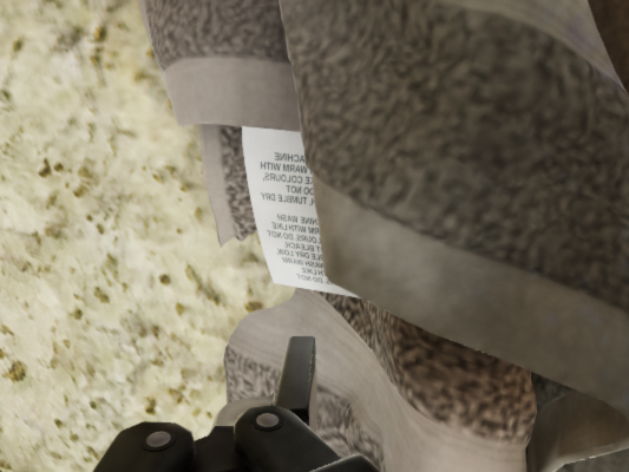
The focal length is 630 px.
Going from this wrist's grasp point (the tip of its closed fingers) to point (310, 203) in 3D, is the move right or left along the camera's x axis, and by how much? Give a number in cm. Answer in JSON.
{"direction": "left", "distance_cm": 3.8}

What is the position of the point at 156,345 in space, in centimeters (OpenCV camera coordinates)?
(-6.1, 4.2, 24.7)

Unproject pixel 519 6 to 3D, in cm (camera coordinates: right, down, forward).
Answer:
(3.4, -3.7, 10.3)

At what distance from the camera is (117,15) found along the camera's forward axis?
21.7 centimetres

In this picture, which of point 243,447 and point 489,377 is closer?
point 243,447

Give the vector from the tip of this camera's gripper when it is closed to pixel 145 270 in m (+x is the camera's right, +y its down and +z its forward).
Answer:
(-0.101, -0.020, 0.074)

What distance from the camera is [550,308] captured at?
11.2 cm

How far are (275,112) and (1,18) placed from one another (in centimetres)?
13.4

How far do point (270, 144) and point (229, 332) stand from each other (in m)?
0.09

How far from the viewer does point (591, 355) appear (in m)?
0.11

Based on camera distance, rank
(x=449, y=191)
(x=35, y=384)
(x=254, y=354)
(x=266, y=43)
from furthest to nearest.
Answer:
1. (x=35, y=384)
2. (x=254, y=354)
3. (x=266, y=43)
4. (x=449, y=191)

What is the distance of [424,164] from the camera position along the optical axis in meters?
0.11

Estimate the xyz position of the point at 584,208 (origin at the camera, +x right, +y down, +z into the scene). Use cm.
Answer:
(4.9, -0.5, 11.4)

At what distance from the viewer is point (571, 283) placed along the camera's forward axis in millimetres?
113

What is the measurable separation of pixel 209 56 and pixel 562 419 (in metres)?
0.13

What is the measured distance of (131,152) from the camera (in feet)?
0.75

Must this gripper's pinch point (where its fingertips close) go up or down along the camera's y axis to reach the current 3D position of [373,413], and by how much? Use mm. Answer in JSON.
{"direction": "down", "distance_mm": 19}

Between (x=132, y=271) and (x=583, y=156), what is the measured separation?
17.8cm

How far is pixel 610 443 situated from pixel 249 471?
0.244 ft

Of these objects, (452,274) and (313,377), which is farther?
(313,377)

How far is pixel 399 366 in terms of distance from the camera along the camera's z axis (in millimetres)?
144

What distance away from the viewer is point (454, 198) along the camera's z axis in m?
0.11

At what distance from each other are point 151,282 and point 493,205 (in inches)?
6.40

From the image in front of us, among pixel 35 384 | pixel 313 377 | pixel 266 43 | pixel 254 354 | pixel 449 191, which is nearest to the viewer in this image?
pixel 449 191

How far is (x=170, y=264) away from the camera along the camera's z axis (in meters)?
0.23

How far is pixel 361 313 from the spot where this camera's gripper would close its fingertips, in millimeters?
29

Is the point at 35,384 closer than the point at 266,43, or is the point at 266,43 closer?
the point at 266,43
